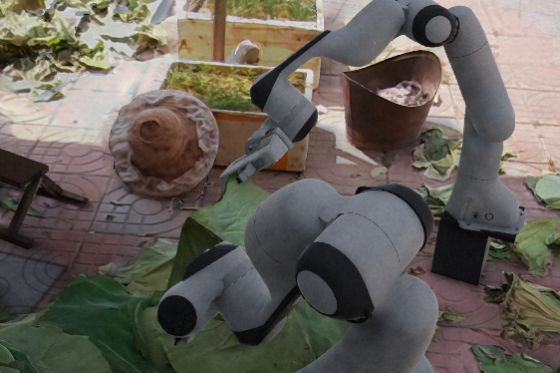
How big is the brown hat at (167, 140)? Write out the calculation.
True span ≈ 36.5 cm
Edge pixels: (145, 196), (187, 92)
Span in the image = sqrt((187 - 145)^2 + (196 - 92)^2) = 112 px
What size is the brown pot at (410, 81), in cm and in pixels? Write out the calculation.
True span ≈ 33.1 cm
Edge pixels: (343, 105), (434, 97)
Span in the image = sqrt((434 - 343)^2 + (105 - 97)^2) = 91 px
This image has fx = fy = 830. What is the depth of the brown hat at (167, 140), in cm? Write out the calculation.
Distance = focal length * true span / span in the image = 830 * 36.5 / 112 = 270.5 cm
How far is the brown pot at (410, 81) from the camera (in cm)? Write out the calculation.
Distance = focal length * true span / span in the image = 830 * 33.1 / 91 = 301.9 cm
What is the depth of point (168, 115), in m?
2.637
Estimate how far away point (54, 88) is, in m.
3.301
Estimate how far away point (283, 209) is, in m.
1.131
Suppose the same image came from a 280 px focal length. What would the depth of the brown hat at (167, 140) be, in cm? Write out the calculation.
Distance = focal length * true span / span in the image = 280 * 36.5 / 112 = 91.2 cm
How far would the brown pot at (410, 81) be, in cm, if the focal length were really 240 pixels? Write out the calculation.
Distance = focal length * true span / span in the image = 240 * 33.1 / 91 = 87.3 cm
